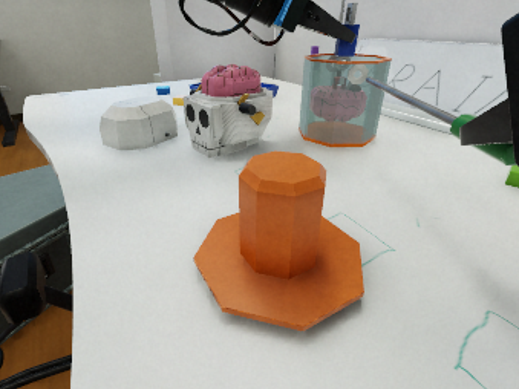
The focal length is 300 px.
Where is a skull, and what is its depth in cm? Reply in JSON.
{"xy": [238, 127], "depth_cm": 33.5}
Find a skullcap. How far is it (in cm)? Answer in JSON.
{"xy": [124, 129], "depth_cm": 36.6}
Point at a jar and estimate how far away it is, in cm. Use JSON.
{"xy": [334, 123], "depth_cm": 36.3}
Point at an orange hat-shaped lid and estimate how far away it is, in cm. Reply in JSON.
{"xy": [285, 242], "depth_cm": 16.2}
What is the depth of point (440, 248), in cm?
21.0
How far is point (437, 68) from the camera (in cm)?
45.8
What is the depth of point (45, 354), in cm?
79.5
